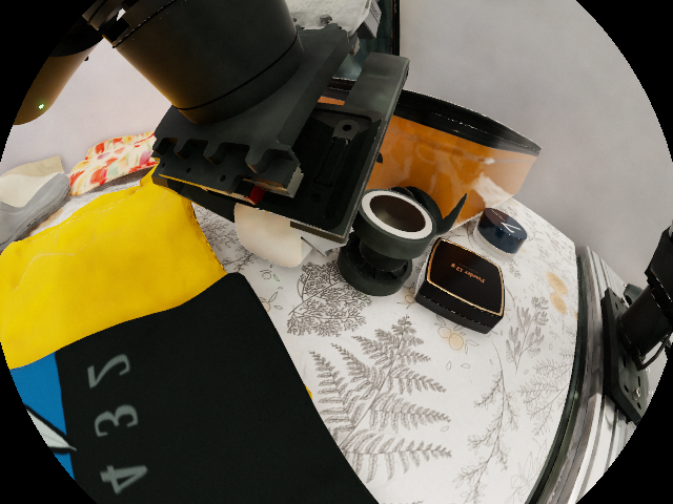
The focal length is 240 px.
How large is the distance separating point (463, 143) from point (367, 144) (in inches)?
4.06

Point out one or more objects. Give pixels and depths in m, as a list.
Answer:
- dark round container (494,250): 0.210 m
- black square compact case (471,292): 0.140 m

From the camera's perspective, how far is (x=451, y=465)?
7.4cm

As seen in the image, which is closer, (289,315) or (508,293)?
(289,315)

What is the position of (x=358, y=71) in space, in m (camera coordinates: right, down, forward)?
(0.059, -0.490, 0.522)

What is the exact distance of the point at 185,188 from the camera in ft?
0.37

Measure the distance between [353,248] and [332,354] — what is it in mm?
78

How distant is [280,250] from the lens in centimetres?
15.4

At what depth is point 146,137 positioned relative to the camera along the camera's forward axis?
1.168ft

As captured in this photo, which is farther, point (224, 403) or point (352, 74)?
point (352, 74)

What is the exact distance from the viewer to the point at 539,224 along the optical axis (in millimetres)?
323

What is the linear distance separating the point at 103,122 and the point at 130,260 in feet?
1.50

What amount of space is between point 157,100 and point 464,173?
0.57 meters

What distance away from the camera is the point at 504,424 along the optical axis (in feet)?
0.29

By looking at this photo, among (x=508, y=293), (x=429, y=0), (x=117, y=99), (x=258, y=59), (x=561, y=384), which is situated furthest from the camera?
(x=429, y=0)

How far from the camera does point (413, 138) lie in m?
0.15

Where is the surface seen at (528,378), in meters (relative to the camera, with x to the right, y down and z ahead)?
(0.131, 0.087, 0.111)

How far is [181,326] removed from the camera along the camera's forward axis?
7.6 centimetres
